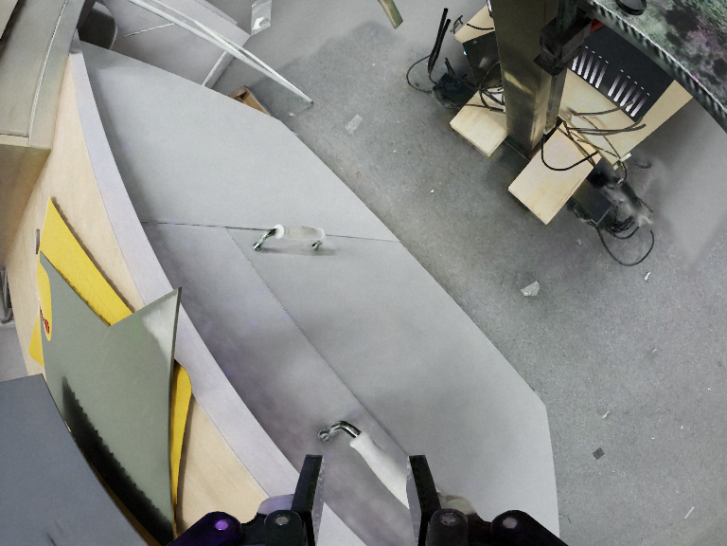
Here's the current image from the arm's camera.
Question: Of pixel (x=67, y=49) and the grey-green folder at (x=132, y=413), is the latter farther from the camera?
Answer: No.

Question: What's the depth to pixel (x=143, y=298)? Round it.
Answer: Roughly 7 in.

Question: What's the distance to the yellow envelope at (x=65, y=259) from the camera position? Round it.
Answer: Roughly 9 in.

